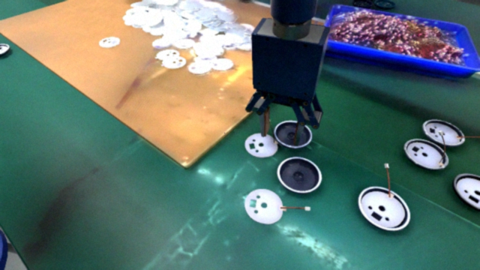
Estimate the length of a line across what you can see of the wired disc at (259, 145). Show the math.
True size ≈ 5.4 cm
Edge pixels: (245, 145), (277, 145)
Size in the image = 277 − 245 = 32 px
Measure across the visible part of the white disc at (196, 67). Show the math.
True size ≈ 5.4 cm
Edge pixels: (188, 67), (211, 67)
Size in the image = 211 − 188 = 23 px
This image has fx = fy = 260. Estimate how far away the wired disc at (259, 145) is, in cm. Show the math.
Distance = focal length × true size / size in the image = 260 × 5.4 / 32 = 43.9 cm
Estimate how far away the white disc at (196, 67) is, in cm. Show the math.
Distance = focal length × true size / size in the image = 260 × 5.4 / 23 = 61.0 cm
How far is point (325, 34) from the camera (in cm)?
28.9
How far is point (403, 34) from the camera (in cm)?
64.5
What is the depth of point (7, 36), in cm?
73.8
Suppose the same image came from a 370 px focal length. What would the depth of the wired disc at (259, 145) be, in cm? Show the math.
Distance = focal length × true size / size in the image = 370 × 5.4 / 32 = 62.4 cm
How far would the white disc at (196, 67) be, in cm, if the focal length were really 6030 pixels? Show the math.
Distance = focal length × true size / size in the image = 6030 × 5.4 / 23 = 1415.7 cm
